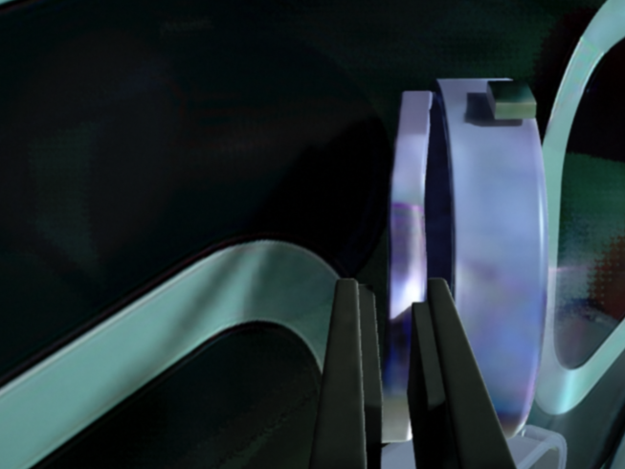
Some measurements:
Give the 3D distance separating the surface at column 301, row 386 and the surface at column 254, row 401. Give it in mm. Number only.
21
What's the z-distance of the surface at column 31, row 125 from the camera? Give it in mm. Number only.
185
How far into the scene is the surface at column 575, row 190, counting from the camera? Give it in mm. Number only.
401
